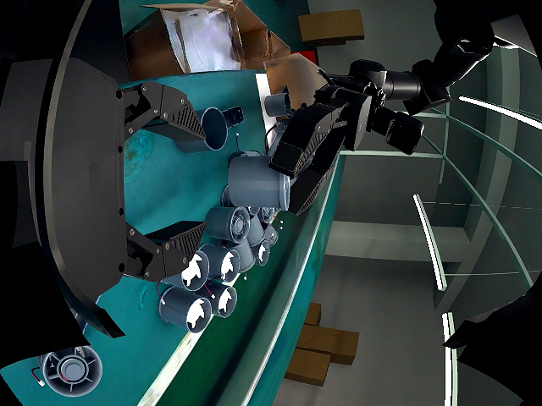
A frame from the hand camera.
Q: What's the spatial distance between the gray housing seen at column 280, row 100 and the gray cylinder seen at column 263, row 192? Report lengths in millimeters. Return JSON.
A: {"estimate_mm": 391}
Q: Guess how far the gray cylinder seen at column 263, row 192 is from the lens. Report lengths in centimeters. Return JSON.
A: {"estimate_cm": 20.5}
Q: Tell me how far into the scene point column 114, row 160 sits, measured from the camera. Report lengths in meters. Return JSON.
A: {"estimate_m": 0.068}
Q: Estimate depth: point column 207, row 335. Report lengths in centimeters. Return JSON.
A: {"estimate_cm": 36.7}
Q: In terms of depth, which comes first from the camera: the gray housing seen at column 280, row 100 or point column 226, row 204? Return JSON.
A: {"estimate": "point column 226, row 204"}
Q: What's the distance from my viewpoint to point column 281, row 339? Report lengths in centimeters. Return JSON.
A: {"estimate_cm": 77.0}
